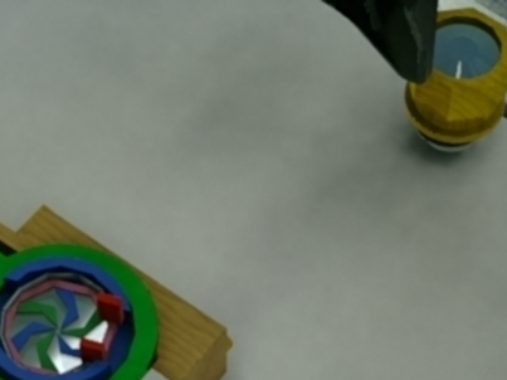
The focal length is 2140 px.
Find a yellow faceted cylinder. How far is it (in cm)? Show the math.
Position in the image: (454, 97)
Opposite edges: (433, 147), (490, 17)
Size in the image = sqrt((490 - 433)^2 + (147 - 17)^2) = 142 px
True size ≈ 6.7 cm
Depth = focal length * true size / size in the image = 2140 * 6.7 / 142 = 101.0 cm
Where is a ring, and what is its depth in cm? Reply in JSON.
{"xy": [89, 376], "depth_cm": 87.1}
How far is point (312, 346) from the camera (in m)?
0.937
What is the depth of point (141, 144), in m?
0.988
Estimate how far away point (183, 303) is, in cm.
90.2
